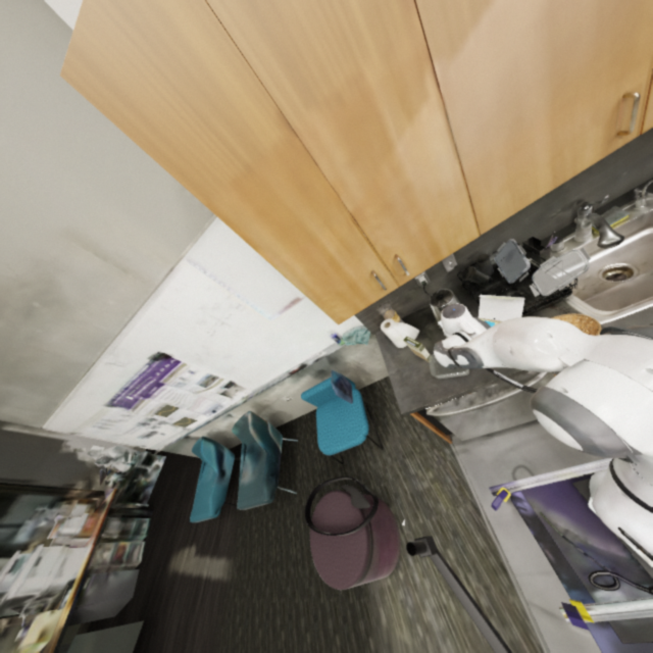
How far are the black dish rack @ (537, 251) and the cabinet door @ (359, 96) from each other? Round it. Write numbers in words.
Forty-two inches
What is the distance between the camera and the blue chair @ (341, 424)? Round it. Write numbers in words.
Seventy-two inches
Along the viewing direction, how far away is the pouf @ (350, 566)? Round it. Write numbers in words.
Forty-nine inches
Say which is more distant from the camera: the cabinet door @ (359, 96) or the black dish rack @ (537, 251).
The black dish rack
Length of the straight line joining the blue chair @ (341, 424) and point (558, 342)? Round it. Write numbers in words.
Sixty-seven inches
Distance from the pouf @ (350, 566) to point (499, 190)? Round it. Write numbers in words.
Seventy-eight inches
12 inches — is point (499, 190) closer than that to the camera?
No
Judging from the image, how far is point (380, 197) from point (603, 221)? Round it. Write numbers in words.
Thirty-seven inches
